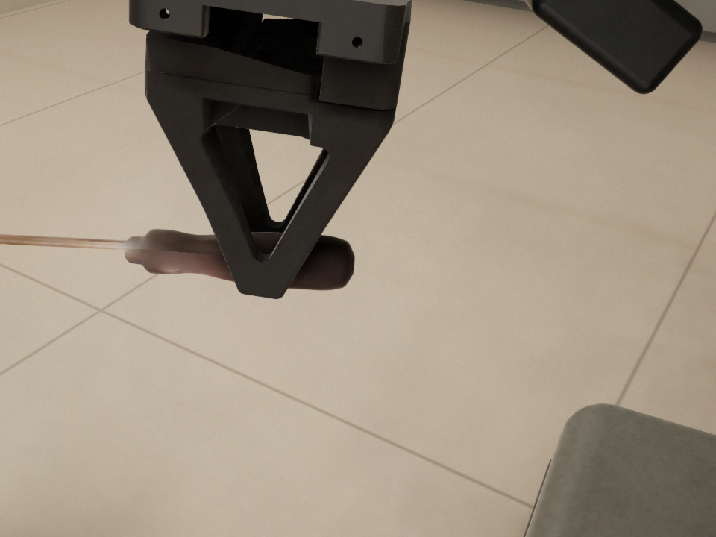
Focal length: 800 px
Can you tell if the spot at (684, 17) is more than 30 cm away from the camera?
no
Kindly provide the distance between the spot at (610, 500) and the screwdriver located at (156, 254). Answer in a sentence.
They're about 49.7 cm apart.
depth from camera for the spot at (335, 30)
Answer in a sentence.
It's about 18.4 cm away.
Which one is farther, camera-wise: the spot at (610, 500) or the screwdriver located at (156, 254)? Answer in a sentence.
The spot at (610, 500) is the farther one.
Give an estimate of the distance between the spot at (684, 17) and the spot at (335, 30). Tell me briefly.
9.2 cm
